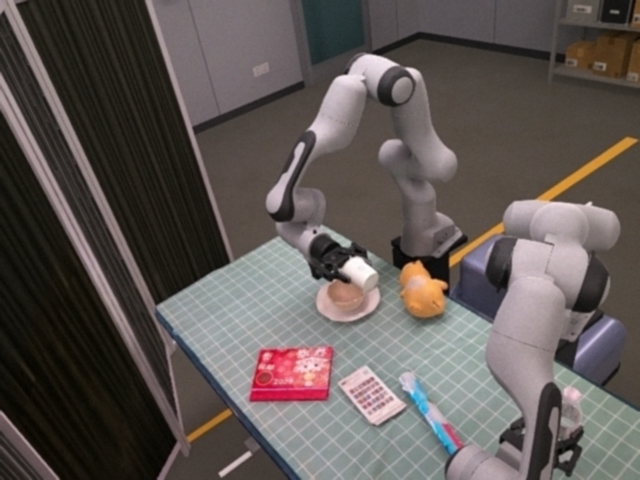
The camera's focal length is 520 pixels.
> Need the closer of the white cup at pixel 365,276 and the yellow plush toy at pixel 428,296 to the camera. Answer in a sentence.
The white cup is the nearer one.
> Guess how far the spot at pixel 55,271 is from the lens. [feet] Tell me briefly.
Approximately 4.8 ft.
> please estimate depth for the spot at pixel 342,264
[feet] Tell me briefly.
4.5 ft or so.
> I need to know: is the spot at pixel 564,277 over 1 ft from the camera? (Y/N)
Y
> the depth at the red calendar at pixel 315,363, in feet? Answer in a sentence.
Its depth is about 4.8 ft.
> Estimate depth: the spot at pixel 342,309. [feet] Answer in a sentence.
It's 5.2 ft away.
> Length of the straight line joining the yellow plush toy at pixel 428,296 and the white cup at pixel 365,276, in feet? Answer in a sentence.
It comes to 1.0 ft.
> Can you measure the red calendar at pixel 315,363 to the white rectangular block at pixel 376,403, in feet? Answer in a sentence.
They're about 0.7 ft apart.
